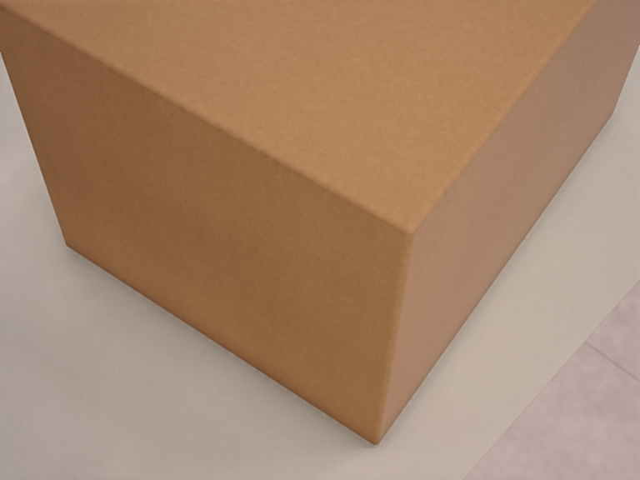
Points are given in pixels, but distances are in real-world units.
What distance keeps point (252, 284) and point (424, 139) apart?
0.596 feet

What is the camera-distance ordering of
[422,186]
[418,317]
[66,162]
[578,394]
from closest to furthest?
[422,186] < [418,317] < [66,162] < [578,394]

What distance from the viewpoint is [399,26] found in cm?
59.4

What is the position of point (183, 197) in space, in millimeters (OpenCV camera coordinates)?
(-89, -28, 633)

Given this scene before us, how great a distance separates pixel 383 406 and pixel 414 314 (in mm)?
97

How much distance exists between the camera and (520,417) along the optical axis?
751mm

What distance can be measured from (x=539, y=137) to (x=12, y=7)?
14.10 inches

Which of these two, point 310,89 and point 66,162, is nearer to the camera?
point 310,89

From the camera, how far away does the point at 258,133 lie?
1.777 feet

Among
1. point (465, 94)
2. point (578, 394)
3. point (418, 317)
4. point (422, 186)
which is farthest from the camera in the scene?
point (578, 394)

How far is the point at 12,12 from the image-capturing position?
1.964ft

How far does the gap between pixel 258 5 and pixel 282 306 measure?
19.9 centimetres

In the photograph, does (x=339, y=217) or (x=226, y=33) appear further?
(x=226, y=33)

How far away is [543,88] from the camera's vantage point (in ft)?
1.986

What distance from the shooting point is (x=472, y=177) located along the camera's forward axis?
0.561 m

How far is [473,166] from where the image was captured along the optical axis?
1.798 ft

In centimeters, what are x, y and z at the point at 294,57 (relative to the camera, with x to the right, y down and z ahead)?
(-1.5, -10.9, 57.7)

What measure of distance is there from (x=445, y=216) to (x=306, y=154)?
0.087 m

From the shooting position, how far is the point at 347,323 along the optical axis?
619mm

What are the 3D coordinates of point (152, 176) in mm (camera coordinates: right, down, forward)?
(-110, -42, 639)

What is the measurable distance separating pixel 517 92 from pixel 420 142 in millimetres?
70

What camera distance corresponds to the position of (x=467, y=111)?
554 millimetres

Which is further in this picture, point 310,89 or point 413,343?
point 413,343
